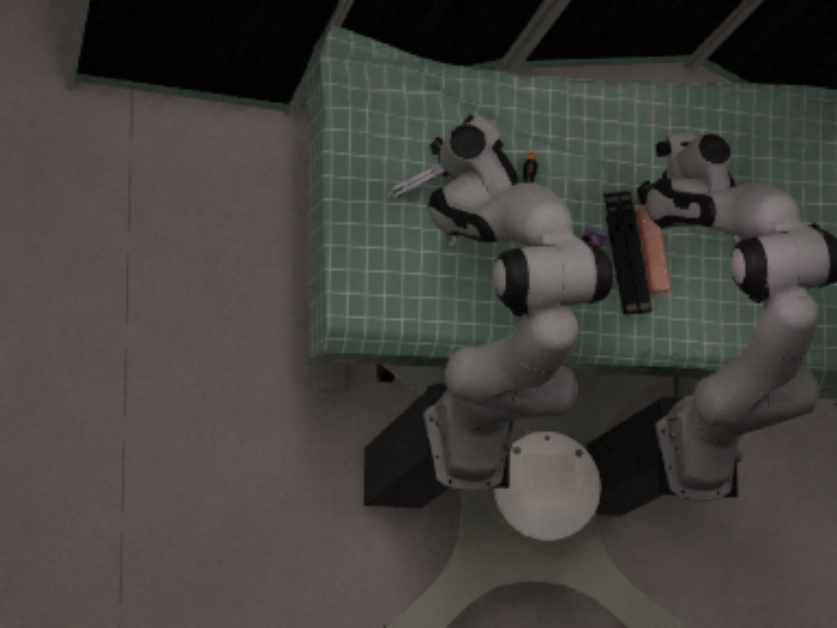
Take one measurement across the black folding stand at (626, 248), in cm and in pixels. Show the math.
True size ≈ 26.4 cm
Edges: (616, 194), (638, 313)
Size in pixels = √((638 − 616)² + (313 − 194)²) = 121 px
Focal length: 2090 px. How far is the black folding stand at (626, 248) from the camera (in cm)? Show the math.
Distance from the camera = focal length × true size ÷ size in pixels = 2090 × 26.4 ÷ 121 = 456.0 cm
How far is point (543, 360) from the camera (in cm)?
375.5
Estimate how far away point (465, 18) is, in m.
4.856
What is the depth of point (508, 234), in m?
3.834
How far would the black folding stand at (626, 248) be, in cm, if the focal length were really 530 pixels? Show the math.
Distance from the camera = focal length × true size ÷ size in pixels = 530 × 26.4 ÷ 121 = 115.6 cm
